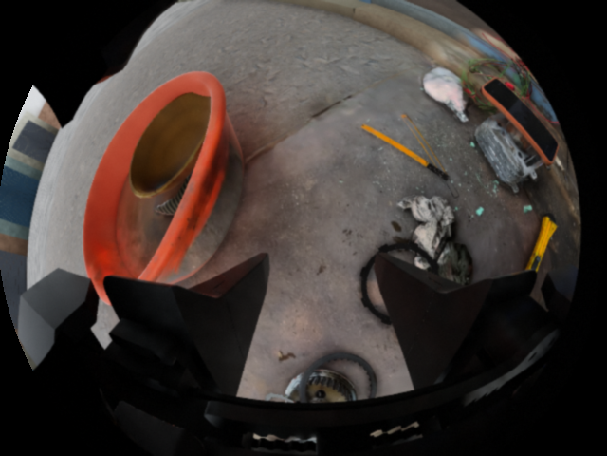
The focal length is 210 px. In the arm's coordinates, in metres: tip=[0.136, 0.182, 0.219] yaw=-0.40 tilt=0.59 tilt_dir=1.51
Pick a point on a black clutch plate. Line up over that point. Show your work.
Black clutch plate: at (368, 267)
Going straight down, the gripper lands at: (342, 269)
Error right in the picture ≈ 0.038 m
Error up in the picture ≈ 0.001 m
Picture right, in the arm's axes = (cos(yaw), sin(yaw)) = (cos(-0.40), sin(-0.40)) = (0.921, -0.389)
Picture up, in the arm's axes = (-sin(yaw), cos(yaw)) = (0.389, 0.921)
Move = error right × picture right + error up × picture up = 0.038 × (0.921, -0.389) + 0.001 × (0.389, 0.921) = (0.035, -0.014) m
Goal = tip + move = (0.136, 0.182) + (0.035, -0.014) = (0.171, 0.168) m
Distance to move = √(0.035² + (-0.014)²) = 0.038 m
Lined up before moving (within 0.02 m)? 0.038 ≥ 0.02, so no
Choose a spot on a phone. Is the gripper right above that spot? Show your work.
Phone: at (505, 101)
Going straight down, the gripper lands at: (342, 269)
Error right in the picture ≈ 0.299 m
Error up in the picture ≈ 0.233 m
Picture right, in the arm's axes = (cos(yaw), sin(yaw)) = (cos(-0.40), sin(-0.40)) = (0.921, -0.389)
Picture up, in the arm's axes = (-sin(yaw), cos(yaw)) = (0.389, 0.921)
Move = error right × picture right + error up × picture up = 0.299 × (0.921, -0.389) + 0.233 × (0.389, 0.921) = (0.366, 0.098) m
Goal = tip + move = (0.136, 0.182) + (0.366, 0.098) = (0.502, 0.280) m
Distance to move = √(0.366² + 0.098²) = 0.379 m
Lined up (within 0.02 m)? 0.379 ≥ 0.02, so no
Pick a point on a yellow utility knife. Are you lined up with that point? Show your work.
Yellow utility knife: at (541, 242)
Going straight down, the gripper lands at: (342, 269)
Error right in the picture ≈ 0.382 m
Error up in the picture ≈ 0.013 m
Picture right, in the arm's axes = (cos(yaw), sin(yaw)) = (cos(-0.40), sin(-0.40)) = (0.921, -0.389)
Picture up, in the arm's axes = (-sin(yaw), cos(yaw)) = (0.389, 0.921)
Move = error right × picture right + error up × picture up = 0.382 × (0.921, -0.389) + 0.013 × (0.389, 0.921) = (0.357, -0.137) m
Goal = tip + move = (0.136, 0.182) + (0.357, -0.137) = (0.493, 0.045) m
Distance to move = √(0.357² + (-0.137)²) = 0.382 m
Lined up (within 0.02 m)? 0.382 ≥ 0.02, so no
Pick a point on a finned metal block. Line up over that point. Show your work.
Finned metal block: at (513, 162)
Going straight down, the gripper lands at: (342, 269)
Error right in the picture ≈ 0.302 m
Error up in the picture ≈ 0.142 m
Picture right, in the arm's axes = (cos(yaw), sin(yaw)) = (cos(-0.40), sin(-0.40)) = (0.921, -0.389)
Picture up, in the arm's axes = (-sin(yaw), cos(yaw)) = (0.389, 0.921)
Move = error right × picture right + error up × picture up = 0.302 × (0.921, -0.389) + 0.142 × (0.389, 0.921) = (0.333, 0.013) m
Goal = tip + move = (0.136, 0.182) + (0.333, 0.013) = (0.469, 0.195) m
Distance to move = √(0.333² + 0.013²) = 0.333 m
Lined up before moving (within 0.02 m)? 0.333 ≥ 0.02, so no
